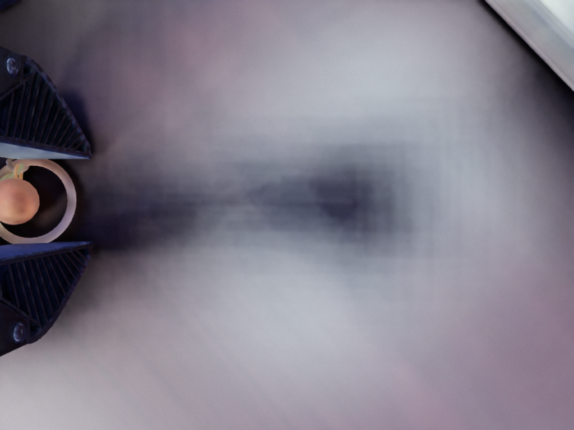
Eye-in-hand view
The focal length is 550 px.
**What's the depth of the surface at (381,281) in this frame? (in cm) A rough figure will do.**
18 centimetres.

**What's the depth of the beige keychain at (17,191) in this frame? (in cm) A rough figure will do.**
18 centimetres.

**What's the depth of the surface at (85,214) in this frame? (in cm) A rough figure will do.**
19 centimetres.

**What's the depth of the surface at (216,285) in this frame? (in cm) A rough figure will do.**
19 centimetres.

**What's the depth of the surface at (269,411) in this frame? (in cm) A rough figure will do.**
19 centimetres.

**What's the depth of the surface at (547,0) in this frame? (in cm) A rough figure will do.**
15 centimetres.

